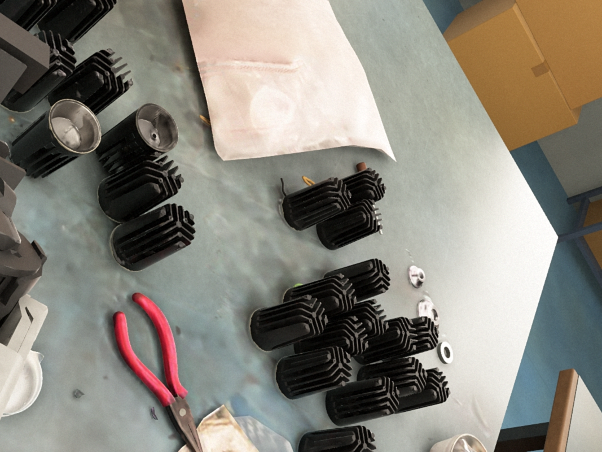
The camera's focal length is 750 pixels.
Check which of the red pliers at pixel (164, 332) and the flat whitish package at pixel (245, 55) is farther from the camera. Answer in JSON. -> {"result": "flat whitish package"}
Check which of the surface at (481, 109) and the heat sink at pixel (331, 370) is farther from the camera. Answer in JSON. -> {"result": "surface at (481, 109)"}
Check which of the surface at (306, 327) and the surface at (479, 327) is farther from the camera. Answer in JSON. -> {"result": "surface at (479, 327)"}
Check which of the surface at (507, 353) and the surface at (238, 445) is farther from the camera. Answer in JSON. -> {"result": "surface at (507, 353)"}
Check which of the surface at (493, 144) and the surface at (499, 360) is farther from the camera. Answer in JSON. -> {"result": "surface at (493, 144)"}
